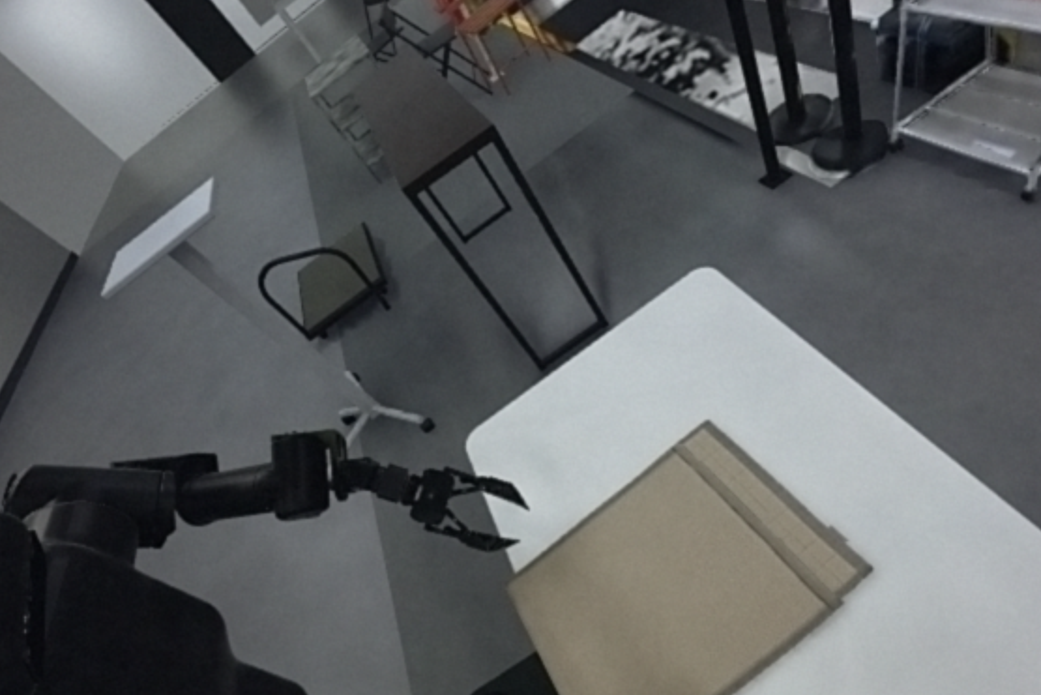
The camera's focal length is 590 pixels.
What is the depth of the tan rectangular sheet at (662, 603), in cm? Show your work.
Actual size ~ 42.6 cm
Edges: (556, 689), (795, 496)
Size in the image = sqrt((795 - 556)**2 + (689 - 496)**2) = 307 px
Distance from the camera = focal length * actual size / size in the image = 590 * 42.6 / 307 = 81.9 cm
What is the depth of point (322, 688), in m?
2.03
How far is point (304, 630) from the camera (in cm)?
222.4
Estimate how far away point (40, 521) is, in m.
0.56
